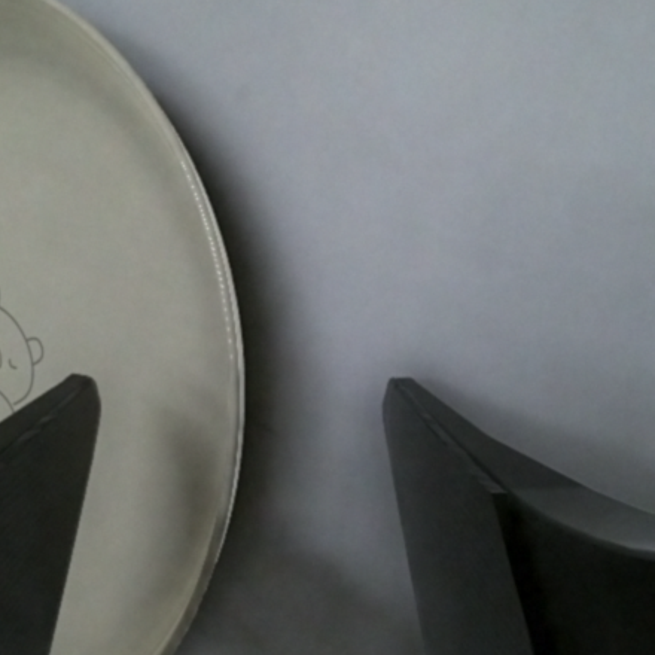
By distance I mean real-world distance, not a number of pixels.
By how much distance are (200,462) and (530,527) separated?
4.03 inches

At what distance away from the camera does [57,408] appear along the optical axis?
120 mm

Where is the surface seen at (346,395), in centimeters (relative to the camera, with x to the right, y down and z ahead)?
(0.4, 1.5, 16.2)

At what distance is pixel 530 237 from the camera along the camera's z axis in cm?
14.5

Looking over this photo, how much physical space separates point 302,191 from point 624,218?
0.218 ft

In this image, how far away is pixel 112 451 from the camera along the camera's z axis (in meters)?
0.185

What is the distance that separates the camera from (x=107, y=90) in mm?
169

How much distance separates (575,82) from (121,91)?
0.319 feet

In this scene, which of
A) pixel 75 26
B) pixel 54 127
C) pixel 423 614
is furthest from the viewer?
pixel 54 127

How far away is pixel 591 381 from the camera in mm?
142

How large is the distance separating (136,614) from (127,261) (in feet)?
0.290

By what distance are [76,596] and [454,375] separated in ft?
0.391

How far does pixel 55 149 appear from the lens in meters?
0.187

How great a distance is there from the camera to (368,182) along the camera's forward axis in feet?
0.517

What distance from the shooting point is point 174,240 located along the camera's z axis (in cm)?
17.1

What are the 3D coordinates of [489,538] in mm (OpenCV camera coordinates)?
(20, 26, 92)

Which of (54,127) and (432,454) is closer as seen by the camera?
(432,454)

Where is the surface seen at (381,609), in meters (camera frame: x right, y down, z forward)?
(0.012, 0.062, 0.161)

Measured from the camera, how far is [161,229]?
0.567ft

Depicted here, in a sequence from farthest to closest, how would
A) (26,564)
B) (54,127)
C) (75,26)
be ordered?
(54,127) → (75,26) → (26,564)

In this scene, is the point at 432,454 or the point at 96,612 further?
the point at 96,612
